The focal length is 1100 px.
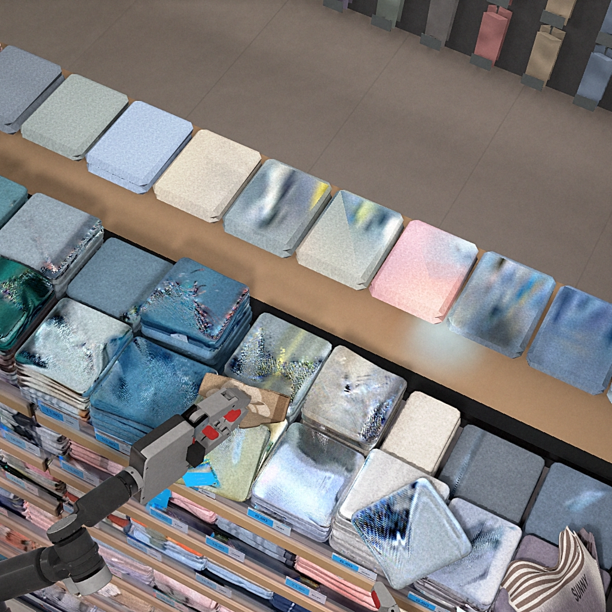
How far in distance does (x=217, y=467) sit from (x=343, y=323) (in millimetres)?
512

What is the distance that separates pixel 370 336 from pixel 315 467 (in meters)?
0.40

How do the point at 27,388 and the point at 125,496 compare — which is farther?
the point at 27,388

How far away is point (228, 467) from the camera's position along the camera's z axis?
211.8cm

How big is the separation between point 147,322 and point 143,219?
0.42 m

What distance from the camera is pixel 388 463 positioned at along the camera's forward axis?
2.15 metres

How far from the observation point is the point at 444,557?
6.649 ft

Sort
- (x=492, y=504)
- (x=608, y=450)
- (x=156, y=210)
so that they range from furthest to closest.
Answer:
(x=156, y=210), (x=608, y=450), (x=492, y=504)

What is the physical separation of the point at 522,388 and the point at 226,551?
737 mm

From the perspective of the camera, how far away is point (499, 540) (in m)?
2.10

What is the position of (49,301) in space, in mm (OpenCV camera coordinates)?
(-535, -9, 2285)

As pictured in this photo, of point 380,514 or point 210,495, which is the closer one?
point 380,514

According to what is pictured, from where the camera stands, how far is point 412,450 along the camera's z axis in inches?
86.47

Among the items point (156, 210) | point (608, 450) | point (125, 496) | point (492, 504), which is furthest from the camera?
point (156, 210)

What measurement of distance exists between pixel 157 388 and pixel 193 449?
0.30 m

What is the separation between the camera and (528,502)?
2.23m

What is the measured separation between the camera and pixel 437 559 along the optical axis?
79.62 inches

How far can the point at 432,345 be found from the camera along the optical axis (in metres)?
2.45

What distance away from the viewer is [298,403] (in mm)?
2259

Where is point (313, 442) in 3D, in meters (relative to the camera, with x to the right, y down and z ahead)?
(0.015, 0.274, 2.200)

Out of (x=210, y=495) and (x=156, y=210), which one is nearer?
(x=210, y=495)

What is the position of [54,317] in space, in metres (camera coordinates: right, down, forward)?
(-0.515, 0.024, 2.246)

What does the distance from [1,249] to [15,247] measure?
30 millimetres
